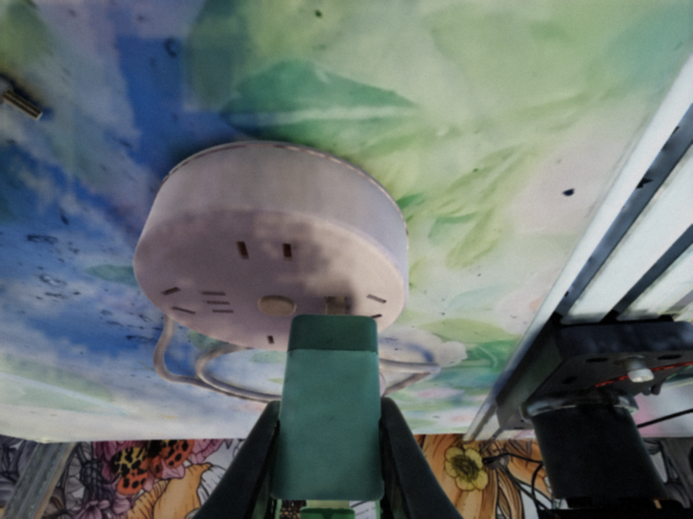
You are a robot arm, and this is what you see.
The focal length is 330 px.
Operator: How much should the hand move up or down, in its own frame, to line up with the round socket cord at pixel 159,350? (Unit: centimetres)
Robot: Move the gripper 5.5 cm down.
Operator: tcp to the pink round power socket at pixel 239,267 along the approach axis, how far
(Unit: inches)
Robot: Estimated 1.0 in.
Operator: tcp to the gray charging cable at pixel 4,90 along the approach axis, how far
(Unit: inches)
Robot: Estimated 1.1 in.
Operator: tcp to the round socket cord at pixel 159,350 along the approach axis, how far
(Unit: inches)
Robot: Estimated 3.2 in.
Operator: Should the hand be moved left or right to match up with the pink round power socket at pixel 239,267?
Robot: The answer is left.
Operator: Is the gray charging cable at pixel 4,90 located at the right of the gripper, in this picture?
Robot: no
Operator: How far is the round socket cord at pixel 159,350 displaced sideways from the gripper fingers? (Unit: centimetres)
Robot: About 10.5 cm left.
